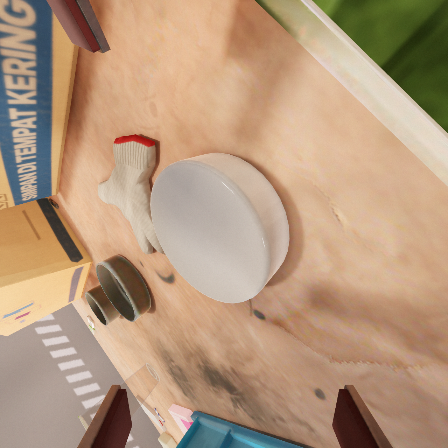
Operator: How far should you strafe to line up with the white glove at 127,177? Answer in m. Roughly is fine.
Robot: Left 0.11 meters.
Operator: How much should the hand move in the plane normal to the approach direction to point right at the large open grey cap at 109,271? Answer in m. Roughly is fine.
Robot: Left 0.22 meters, down 0.10 meters.
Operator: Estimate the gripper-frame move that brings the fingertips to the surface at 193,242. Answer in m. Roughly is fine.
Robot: Left 0.03 meters, up 0.04 meters, forward 0.09 meters.
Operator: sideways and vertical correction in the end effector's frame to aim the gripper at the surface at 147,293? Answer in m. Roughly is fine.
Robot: Left 0.13 meters, down 0.10 meters.
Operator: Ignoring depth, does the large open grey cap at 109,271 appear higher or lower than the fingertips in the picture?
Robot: Higher.
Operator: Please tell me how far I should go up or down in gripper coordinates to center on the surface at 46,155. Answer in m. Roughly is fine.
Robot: Up 0.11 meters.
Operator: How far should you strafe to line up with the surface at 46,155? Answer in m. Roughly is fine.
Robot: Left 0.27 meters.
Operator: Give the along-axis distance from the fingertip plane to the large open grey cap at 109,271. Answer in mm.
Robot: 301 millimeters.
